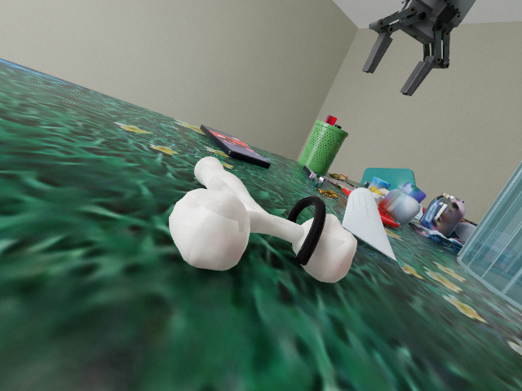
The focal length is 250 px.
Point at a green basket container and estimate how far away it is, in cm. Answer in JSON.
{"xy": [310, 159], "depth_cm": 57.7}
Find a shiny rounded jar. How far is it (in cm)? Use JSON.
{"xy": [441, 221], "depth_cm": 48.1}
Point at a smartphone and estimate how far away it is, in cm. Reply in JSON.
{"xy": [256, 159], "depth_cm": 35.0}
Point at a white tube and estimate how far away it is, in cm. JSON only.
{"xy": [364, 228], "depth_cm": 23.0}
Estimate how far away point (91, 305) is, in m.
0.068
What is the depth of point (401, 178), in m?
0.937
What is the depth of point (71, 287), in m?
0.070
